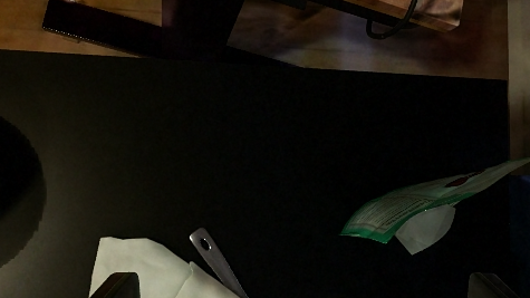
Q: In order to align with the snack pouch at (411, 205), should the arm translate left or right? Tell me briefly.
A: Right, I think.
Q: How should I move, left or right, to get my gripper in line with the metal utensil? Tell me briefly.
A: The metal utensil? left.
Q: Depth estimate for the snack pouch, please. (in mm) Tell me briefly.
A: It's roughly 479 mm from the lens.
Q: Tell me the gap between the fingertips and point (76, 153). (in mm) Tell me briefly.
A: 440 mm.
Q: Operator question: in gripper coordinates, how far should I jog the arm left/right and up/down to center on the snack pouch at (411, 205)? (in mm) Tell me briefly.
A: Move 101 mm right and 52 mm down.
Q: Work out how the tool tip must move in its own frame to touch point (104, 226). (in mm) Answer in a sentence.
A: The gripper should go 193 mm left, 85 mm down and 372 mm forward.
